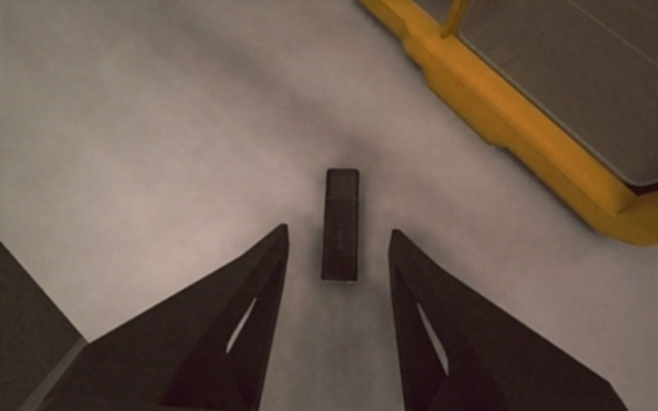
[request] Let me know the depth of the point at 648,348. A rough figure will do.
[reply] ~13 cm
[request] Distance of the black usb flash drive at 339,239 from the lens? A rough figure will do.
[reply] ~14 cm
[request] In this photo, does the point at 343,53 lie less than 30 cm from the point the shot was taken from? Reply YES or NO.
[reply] YES
